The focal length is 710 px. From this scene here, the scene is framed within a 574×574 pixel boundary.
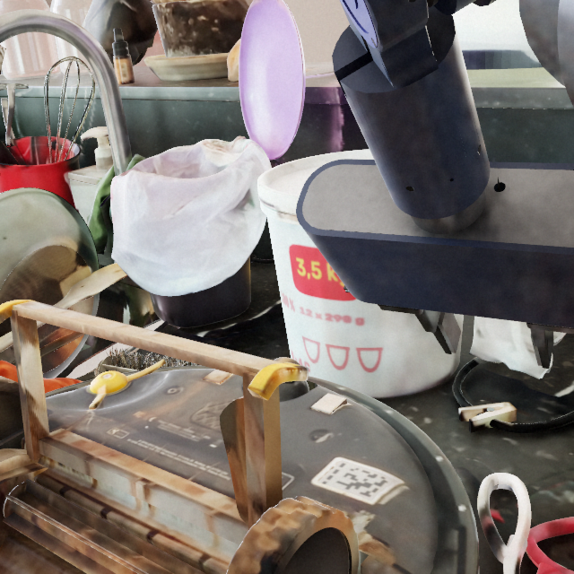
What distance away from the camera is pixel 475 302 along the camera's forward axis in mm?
383

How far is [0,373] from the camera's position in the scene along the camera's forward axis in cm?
60.3

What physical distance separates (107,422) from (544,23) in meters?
0.366

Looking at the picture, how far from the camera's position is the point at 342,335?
0.582 m

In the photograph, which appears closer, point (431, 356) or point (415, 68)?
point (415, 68)

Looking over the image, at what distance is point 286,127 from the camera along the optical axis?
76.5 cm

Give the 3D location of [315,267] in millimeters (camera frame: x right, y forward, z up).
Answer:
(22, 567, 15)

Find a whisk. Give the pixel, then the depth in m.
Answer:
[46,110], 1.055 m

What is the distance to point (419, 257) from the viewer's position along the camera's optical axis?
1.164 feet

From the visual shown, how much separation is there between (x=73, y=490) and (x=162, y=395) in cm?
8.7

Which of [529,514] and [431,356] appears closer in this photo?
[529,514]

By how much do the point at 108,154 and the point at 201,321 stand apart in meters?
0.396

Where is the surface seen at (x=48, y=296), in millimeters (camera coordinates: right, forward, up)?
(-259, 775, -10)

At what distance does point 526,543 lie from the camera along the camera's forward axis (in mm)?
406

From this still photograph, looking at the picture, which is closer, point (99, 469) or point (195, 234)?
point (99, 469)

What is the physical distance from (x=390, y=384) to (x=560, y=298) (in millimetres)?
262

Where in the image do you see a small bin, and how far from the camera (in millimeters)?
[204,237], 687 millimeters

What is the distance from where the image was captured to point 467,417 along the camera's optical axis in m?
0.558

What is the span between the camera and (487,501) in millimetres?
447
